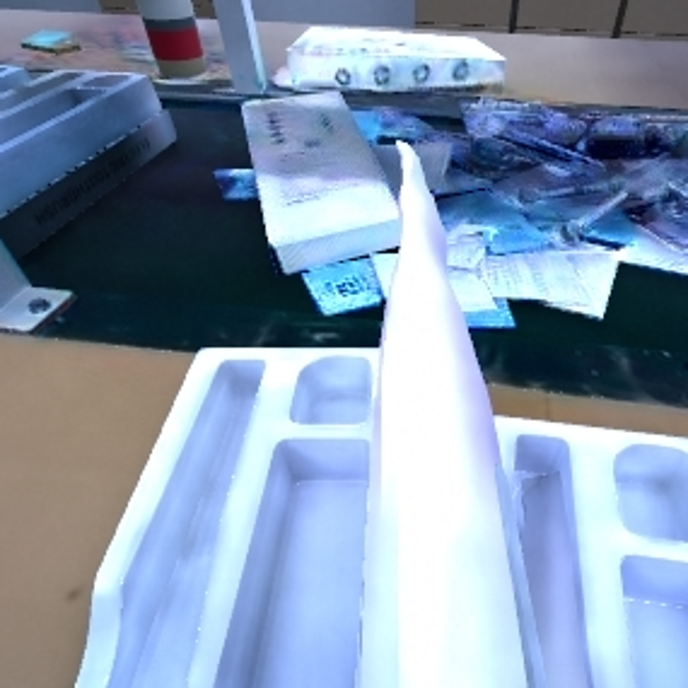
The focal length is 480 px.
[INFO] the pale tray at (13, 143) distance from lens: 43 centimeters
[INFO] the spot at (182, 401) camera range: 23 centimeters
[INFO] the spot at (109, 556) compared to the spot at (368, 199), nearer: The spot at (109, 556)
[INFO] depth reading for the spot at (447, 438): 7 centimeters
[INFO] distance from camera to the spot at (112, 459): 26 centimeters
